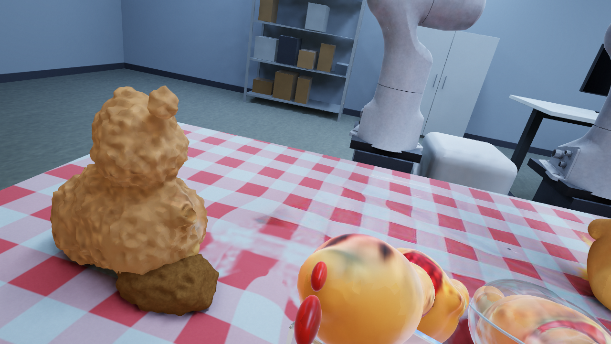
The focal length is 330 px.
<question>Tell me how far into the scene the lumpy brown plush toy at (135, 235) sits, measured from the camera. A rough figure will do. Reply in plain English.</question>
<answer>It's roughly 27 centimeters from the lens.</answer>
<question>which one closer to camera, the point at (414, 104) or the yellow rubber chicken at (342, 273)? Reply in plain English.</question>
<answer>Looks like the yellow rubber chicken at (342, 273).</answer>
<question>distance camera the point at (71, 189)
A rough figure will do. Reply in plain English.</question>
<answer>About 29 centimeters.</answer>
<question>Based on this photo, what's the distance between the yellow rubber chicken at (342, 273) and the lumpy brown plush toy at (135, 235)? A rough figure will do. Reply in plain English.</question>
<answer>It's about 24 centimeters.</answer>
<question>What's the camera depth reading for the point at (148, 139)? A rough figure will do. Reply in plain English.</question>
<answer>Approximately 25 centimeters.</answer>
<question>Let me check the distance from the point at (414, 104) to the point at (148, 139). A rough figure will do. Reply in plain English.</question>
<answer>I'd say 64 centimeters.</answer>
